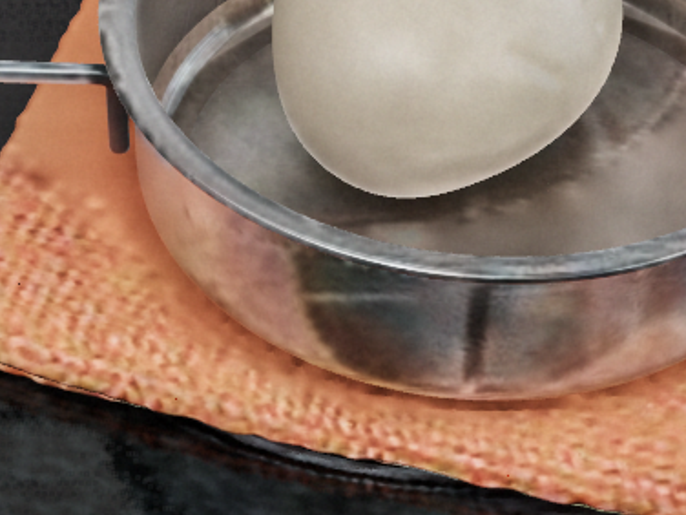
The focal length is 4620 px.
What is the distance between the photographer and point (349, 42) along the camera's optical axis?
58.2 centimetres

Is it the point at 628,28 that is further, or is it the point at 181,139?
the point at 628,28

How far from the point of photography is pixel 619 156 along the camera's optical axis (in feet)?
2.02

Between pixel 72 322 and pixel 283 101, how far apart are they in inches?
1.54

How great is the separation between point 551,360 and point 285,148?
60 mm

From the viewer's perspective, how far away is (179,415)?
0.58m

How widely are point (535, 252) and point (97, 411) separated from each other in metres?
0.06

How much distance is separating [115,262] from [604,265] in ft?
0.24

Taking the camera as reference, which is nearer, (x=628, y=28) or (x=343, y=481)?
(x=343, y=481)

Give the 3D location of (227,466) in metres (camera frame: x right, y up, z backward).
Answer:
(-0.014, -0.026, -0.577)

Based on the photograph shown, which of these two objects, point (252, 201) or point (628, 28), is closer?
point (252, 201)

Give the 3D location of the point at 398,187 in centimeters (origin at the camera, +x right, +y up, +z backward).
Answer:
(0.7, 0.9, -58.9)

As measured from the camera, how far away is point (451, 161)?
584 mm

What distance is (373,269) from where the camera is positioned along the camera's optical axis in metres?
0.56

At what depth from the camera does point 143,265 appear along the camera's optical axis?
1.958 ft

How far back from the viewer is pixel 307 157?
2.011ft

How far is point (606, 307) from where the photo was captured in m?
0.57

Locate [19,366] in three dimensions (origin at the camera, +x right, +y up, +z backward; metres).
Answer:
(-0.041, -0.014, -0.583)

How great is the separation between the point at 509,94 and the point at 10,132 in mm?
77

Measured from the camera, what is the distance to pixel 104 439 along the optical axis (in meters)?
0.58
